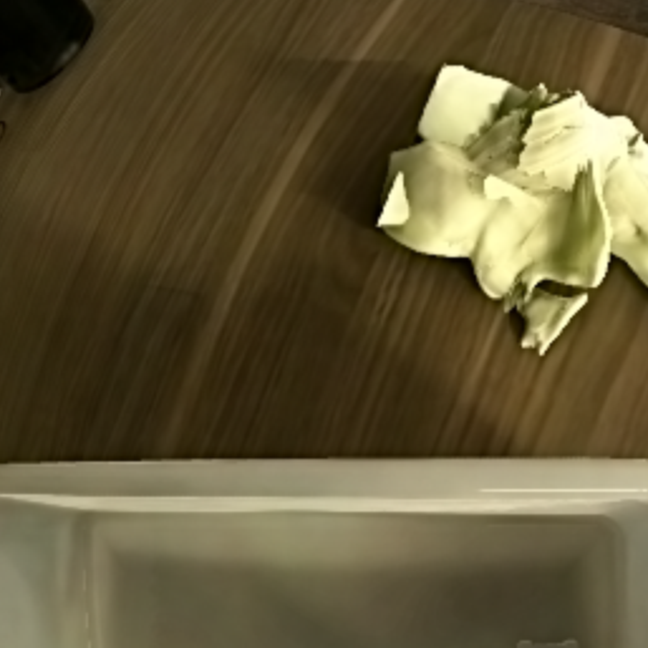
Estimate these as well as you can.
Input: quick check: the point at (x=71, y=97) or the pale yellow-green cloth at pixel (x=503, y=200) closer to cam?
a. the point at (x=71, y=97)
b. the pale yellow-green cloth at pixel (x=503, y=200)
Output: b.
Input: Taking 10 centimeters as the threshold, is the point at (x=467, y=442) beyond it from the camera?
a. Yes
b. No
Output: a.
Input: What is the direct line distance between the pale yellow-green cloth at pixel (x=503, y=200) and the point at (x=71, y=97)?
a. 25.1 centimeters
b. 15.6 centimeters
c. 40.3 centimeters
Output: c.
Input: Tell me how far into the scene the point at (x=485, y=437) sits, measured from the camera.
a. 18.2 centimeters
b. 27.8 centimeters
Output: b.
Input: Distance, the point at (x=371, y=321) to the point at (x=202, y=399)?
a. 1.1 centimeters
b. 5.1 centimeters
c. 10.8 centimeters
d. 2.4 centimeters
Output: c.
Input: How far does the point at (x=190, y=447) lie from the point of view of this shot?
a. 32.2 centimeters
b. 16.0 centimeters
Output: a.
Input: How far away from the viewer does the point at (x=170, y=339) sit?
a. 17.2 centimeters
b. 34.9 centimeters
c. 8.4 centimeters
Output: b.
